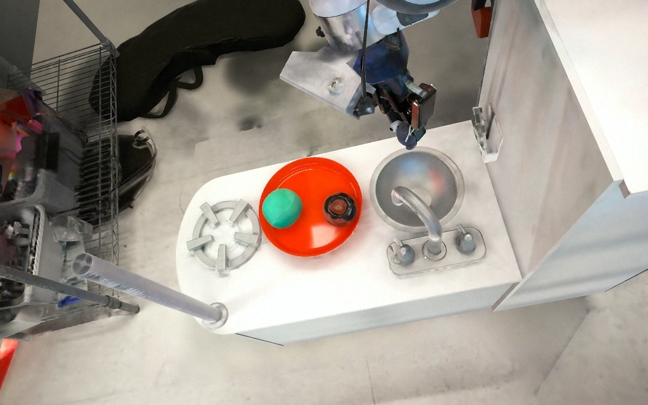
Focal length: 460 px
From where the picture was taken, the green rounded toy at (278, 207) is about 0.760 metres away.
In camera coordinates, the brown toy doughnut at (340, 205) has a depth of 0.776 metres.
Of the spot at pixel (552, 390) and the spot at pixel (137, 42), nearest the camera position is the spot at pixel (552, 390).
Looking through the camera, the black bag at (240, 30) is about 1.527 metres away.
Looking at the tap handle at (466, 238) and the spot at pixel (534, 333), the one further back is the spot at pixel (534, 333).
